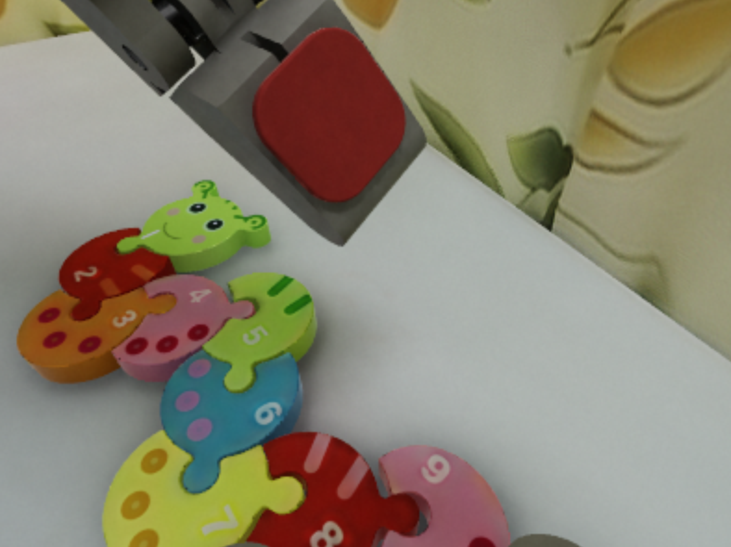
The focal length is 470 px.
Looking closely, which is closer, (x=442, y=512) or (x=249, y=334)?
(x=442, y=512)

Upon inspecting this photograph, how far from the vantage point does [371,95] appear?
10.4 cm

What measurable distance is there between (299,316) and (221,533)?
8.5 cm

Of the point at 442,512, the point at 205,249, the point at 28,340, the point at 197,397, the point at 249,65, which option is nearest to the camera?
the point at 249,65

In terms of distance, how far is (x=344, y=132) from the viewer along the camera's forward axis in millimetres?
102

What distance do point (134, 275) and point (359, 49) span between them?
0.173m

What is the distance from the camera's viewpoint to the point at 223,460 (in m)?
0.161

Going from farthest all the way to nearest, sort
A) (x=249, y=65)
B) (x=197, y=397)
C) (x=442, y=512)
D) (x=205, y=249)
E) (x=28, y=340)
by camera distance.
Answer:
(x=205, y=249)
(x=28, y=340)
(x=197, y=397)
(x=442, y=512)
(x=249, y=65)

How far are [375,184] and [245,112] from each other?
1.33 inches

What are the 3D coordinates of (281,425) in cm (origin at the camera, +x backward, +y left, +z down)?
(-17.1, 3.0, 5.4)

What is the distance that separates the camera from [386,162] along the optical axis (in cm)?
11.2

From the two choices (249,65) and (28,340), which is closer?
(249,65)

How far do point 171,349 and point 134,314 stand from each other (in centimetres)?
2.9

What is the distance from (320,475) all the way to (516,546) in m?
0.068

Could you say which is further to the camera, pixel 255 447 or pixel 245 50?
pixel 255 447

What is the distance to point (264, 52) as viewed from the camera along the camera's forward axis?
9.4cm

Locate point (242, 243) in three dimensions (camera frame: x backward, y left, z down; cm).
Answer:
(-25.5, 6.5, -1.6)

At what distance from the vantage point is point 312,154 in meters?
0.100

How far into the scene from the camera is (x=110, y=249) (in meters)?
0.242

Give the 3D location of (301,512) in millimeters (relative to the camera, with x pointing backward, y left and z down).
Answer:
(-148, 20, 73)

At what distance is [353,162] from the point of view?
0.105m

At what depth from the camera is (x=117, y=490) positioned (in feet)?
0.512

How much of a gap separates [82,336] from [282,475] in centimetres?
10.8
